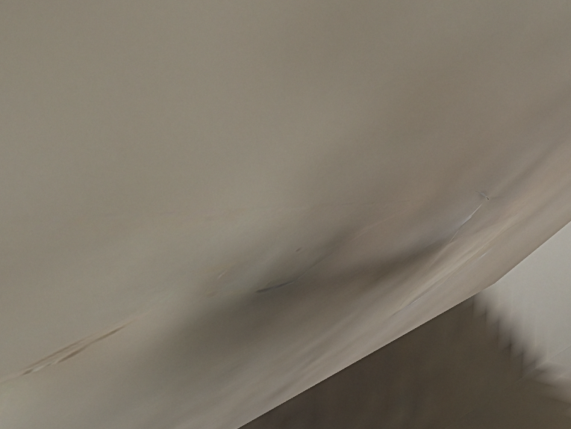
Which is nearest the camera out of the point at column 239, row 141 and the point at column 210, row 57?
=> point at column 210, row 57
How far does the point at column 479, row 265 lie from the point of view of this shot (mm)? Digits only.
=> 1860
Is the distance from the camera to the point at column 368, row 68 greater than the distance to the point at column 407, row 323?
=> Nope
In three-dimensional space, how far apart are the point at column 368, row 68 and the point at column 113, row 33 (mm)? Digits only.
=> 204
